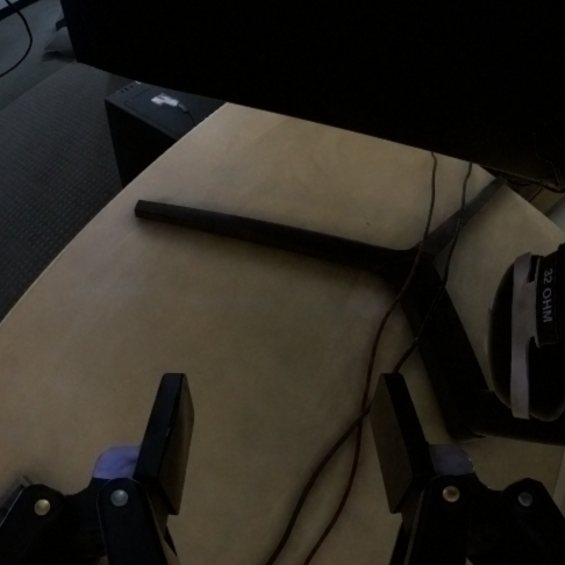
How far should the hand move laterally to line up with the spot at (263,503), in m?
For the spot at (263,503): 0.010 metres left.
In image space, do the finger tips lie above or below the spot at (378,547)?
In the picture, the finger tips are above the spot at (378,547).
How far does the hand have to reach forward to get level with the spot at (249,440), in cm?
Still 9.0 centimetres.
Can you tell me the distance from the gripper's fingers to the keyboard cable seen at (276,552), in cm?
Around 20.5 centimetres to the keyboard cable seen at (276,552).
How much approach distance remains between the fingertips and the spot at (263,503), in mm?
Around 47 millimetres forward.
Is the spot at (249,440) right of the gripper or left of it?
Left!
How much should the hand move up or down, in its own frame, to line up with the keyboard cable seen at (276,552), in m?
The gripper's vertical error to the keyboard cable seen at (276,552), expressed in its own frame, is 0.205 metres down.
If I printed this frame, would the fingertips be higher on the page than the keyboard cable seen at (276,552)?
Yes.
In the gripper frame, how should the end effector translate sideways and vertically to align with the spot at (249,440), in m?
To center the spot at (249,440) on the tool axis, the gripper moves 0.021 metres left and 0.157 metres down.
